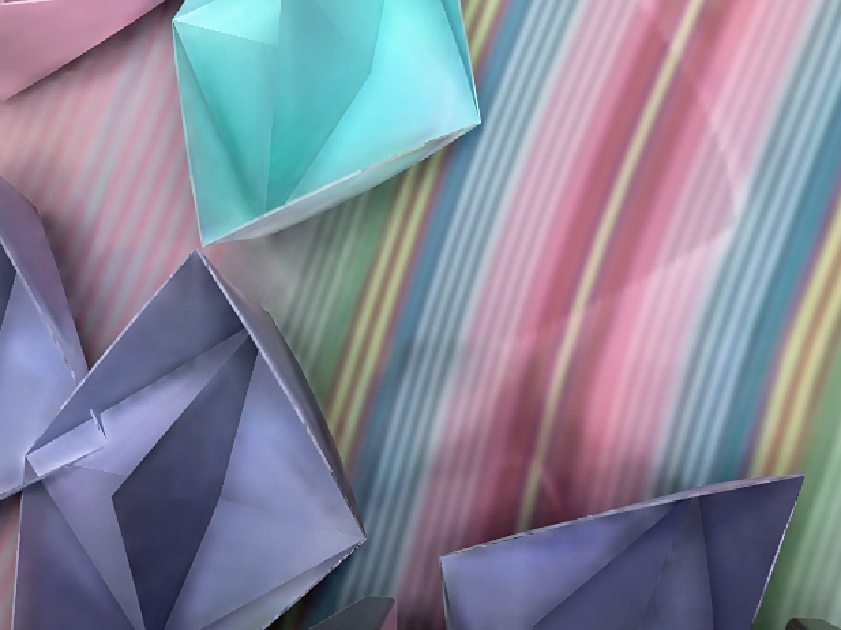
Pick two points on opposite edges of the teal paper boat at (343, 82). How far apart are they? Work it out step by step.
Actual size ≈ 4.4 cm
Edges: (181, 109), (471, 62)
Size in the image = √((471 - 181)² + (109 - 62)²) = 294 px
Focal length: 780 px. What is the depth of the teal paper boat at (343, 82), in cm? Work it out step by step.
Depth = focal length · actual size / size in the image = 780 · 4.4 / 294 = 11.7 cm
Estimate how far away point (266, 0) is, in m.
0.12
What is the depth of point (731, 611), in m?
0.11
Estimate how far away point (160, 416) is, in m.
0.11
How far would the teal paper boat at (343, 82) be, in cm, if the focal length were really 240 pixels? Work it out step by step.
Depth = focal length · actual size / size in the image = 240 · 4.4 / 294 = 3.6 cm
